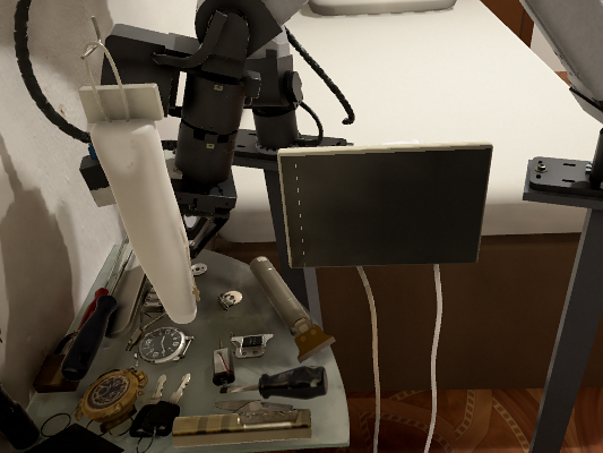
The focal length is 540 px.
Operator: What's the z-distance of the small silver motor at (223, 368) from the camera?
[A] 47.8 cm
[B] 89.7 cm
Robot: A
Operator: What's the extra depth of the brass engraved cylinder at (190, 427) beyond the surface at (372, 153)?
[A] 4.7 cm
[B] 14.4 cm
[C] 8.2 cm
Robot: B
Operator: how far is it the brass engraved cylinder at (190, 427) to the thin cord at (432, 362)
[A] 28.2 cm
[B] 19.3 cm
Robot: B
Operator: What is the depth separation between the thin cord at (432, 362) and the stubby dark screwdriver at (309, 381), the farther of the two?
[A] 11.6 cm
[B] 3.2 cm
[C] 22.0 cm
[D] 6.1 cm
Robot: D
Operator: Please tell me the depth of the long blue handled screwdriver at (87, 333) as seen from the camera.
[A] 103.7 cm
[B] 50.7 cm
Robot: B
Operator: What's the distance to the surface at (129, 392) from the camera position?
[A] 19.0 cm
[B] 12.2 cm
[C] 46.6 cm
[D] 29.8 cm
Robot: C
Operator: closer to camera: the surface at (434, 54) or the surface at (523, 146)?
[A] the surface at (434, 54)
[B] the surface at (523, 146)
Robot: B
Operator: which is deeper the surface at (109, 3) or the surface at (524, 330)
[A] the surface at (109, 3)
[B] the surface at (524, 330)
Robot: B
